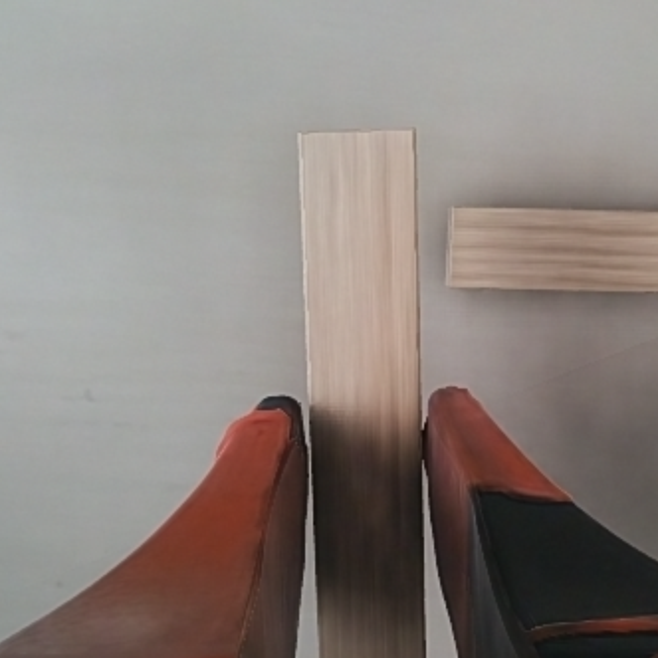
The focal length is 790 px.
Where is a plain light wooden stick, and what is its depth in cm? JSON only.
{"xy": [611, 258], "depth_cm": 17.1}
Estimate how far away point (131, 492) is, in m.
0.182
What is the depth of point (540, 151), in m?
0.177
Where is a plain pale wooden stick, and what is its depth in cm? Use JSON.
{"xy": [385, 546], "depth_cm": 12.4}
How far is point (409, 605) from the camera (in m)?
0.125
